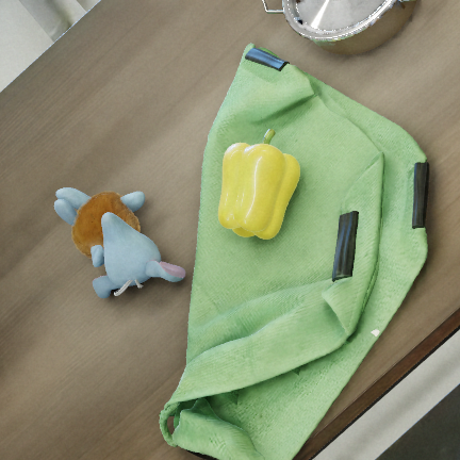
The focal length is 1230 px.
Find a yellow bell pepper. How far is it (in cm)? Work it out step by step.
Location: (274, 181)
Edges: (222, 180), (295, 186)
Apparent size = √((295 − 222)² + (186 − 180)²) = 73 px
Real size ≈ 4.8 cm
Depth = focal length × real size / apparent size = 1230 × 4.8 / 73 = 80.9 cm
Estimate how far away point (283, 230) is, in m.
0.807
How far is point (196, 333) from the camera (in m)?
0.792
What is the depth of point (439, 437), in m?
0.616
